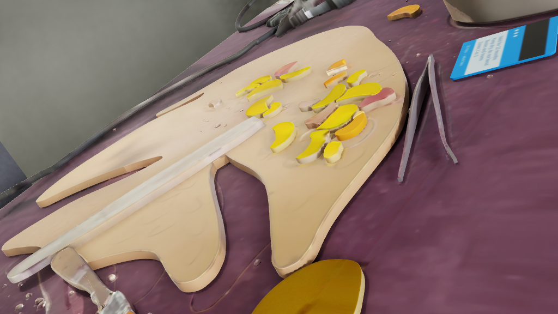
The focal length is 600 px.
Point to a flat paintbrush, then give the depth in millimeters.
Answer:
(107,301), 279 millimeters

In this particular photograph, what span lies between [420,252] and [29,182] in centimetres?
41.8

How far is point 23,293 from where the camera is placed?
1.151 feet

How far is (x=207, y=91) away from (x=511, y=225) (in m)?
0.36

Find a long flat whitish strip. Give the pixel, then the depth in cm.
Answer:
[208,154], 37.4 cm

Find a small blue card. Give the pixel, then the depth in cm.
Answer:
(514,44), 32.7 cm

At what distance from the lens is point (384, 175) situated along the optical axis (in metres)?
0.28

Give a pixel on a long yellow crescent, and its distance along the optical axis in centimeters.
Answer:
(372, 89), 34.4 centimeters

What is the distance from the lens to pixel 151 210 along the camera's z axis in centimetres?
35.1

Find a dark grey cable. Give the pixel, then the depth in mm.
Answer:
(56, 165), 557 mm

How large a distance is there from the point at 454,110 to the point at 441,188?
0.07 meters

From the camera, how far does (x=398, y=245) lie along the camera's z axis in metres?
0.23

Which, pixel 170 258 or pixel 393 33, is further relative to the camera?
pixel 393 33

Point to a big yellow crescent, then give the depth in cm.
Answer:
[283, 138], 34.2 cm

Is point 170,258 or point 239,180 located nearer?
point 170,258

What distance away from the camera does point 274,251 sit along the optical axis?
0.820 feet

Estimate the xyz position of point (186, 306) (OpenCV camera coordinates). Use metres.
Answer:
(-0.040, 0.064, 0.258)

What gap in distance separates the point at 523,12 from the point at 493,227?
192 millimetres

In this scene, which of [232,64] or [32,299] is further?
[232,64]

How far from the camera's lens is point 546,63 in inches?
11.71

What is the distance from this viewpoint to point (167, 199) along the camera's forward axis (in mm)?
354

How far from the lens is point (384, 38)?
1.476ft

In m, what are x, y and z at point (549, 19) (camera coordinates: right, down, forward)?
(0.150, -0.076, 0.334)
